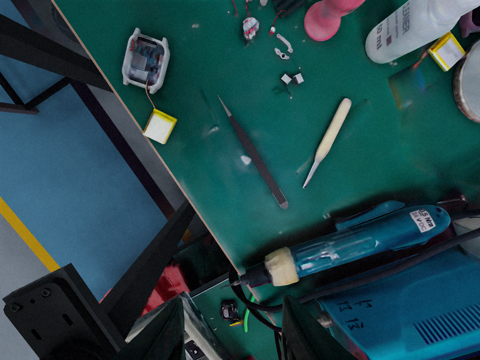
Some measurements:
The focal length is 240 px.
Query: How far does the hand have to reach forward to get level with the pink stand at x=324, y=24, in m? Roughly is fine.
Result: around 0.16 m
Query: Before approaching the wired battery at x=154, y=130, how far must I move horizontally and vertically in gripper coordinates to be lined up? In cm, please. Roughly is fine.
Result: 8 cm to the left, 6 cm up
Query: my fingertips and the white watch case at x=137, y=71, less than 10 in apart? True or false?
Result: true
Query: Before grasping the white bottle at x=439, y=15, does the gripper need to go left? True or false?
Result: false
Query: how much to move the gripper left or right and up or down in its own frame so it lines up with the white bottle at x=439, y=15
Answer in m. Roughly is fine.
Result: 0.13 m to the right, 0.13 m up
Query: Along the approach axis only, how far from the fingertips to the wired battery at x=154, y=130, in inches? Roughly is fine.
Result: around 7 in
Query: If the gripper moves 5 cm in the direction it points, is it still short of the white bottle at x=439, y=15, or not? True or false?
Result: true
